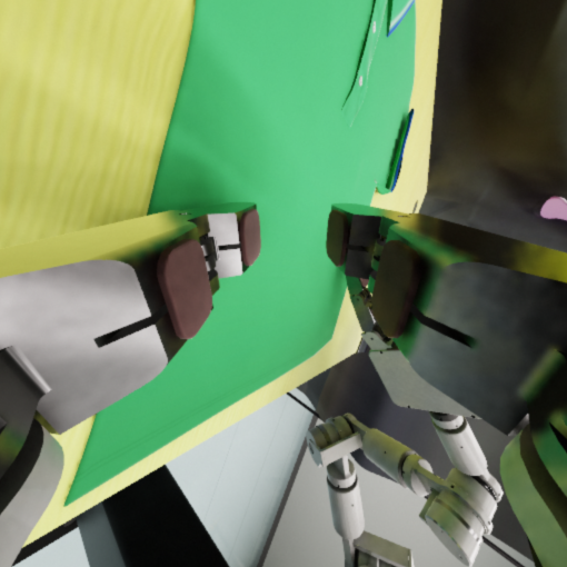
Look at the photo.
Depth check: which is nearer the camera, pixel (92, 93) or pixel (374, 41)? Pixel (92, 93).
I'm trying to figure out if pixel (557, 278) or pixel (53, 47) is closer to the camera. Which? Pixel (557, 278).
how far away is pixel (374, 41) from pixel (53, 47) 310 millimeters.
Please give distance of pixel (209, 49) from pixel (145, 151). 71 millimeters.
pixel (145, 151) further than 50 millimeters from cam Yes.
